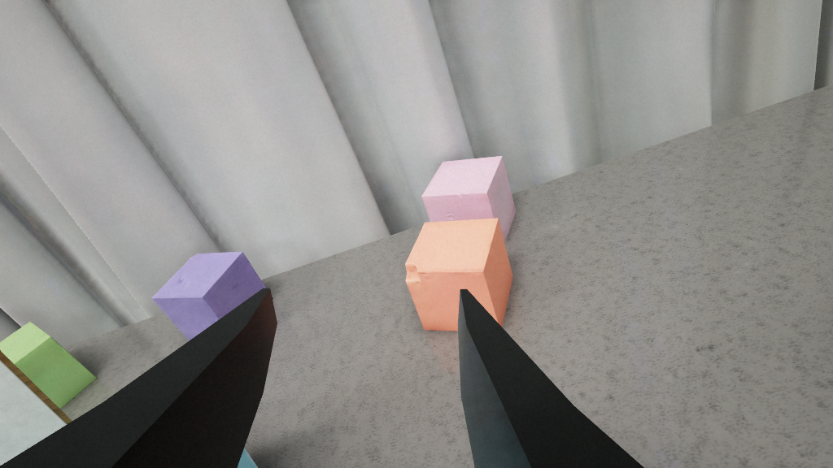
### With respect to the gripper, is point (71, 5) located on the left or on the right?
left

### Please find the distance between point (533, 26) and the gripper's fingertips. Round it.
37 centimeters

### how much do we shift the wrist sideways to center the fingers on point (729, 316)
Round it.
21 centimeters to the right

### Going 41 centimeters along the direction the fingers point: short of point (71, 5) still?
no

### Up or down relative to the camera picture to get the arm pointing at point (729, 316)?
down

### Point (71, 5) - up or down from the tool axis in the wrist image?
up

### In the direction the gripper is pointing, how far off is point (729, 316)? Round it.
14 centimeters

